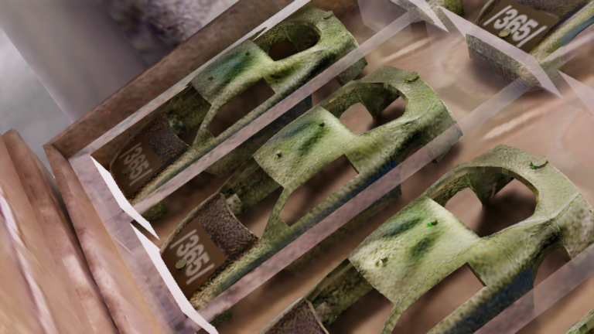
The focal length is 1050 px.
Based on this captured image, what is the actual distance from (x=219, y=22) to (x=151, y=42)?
9.4 centimetres

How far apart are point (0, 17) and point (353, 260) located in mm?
372

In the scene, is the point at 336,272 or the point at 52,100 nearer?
the point at 336,272

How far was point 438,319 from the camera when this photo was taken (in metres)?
0.326

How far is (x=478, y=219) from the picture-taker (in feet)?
1.152

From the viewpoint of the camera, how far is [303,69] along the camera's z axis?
0.439 m

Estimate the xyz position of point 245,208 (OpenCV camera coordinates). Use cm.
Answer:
(-2.0, 1.6, 40.6)

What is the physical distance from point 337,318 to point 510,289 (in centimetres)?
6.6

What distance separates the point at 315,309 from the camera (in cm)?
33.4

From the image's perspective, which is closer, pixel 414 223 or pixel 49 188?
pixel 414 223

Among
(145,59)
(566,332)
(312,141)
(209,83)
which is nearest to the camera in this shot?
(566,332)

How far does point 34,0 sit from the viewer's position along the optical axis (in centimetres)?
57.1

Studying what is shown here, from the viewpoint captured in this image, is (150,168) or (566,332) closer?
(566,332)

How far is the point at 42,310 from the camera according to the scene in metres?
0.284

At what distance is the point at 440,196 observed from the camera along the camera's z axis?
347mm

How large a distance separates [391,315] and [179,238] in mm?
118

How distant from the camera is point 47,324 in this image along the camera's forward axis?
0.279 metres

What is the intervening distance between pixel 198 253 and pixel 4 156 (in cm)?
9.7

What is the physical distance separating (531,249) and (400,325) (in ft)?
0.169

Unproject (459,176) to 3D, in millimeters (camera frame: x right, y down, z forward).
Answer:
(52, 3, 338)

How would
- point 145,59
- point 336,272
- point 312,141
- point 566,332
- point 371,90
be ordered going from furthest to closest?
point 145,59, point 371,90, point 312,141, point 336,272, point 566,332

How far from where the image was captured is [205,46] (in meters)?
0.475

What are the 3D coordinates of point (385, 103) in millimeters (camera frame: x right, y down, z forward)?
(35, -25, 421)
